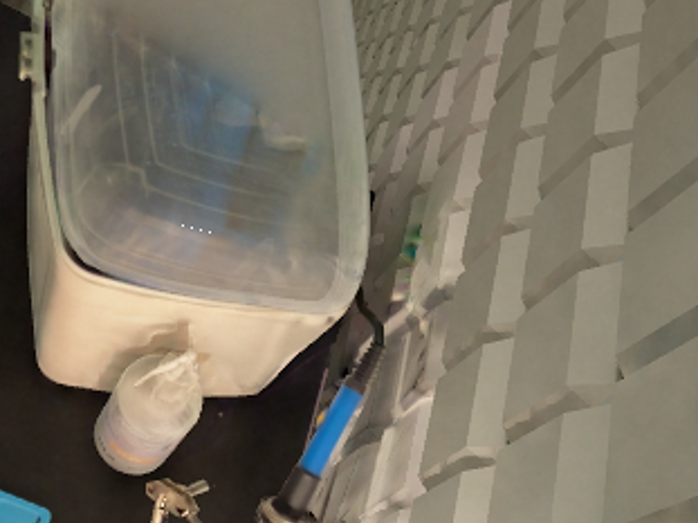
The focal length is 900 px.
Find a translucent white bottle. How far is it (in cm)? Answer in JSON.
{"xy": [133, 411], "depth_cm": 47.7}
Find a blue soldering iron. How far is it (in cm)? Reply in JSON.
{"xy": [357, 393], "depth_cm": 45.3}
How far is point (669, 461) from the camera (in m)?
0.318
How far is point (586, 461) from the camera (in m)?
0.379
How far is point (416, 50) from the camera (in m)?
1.011
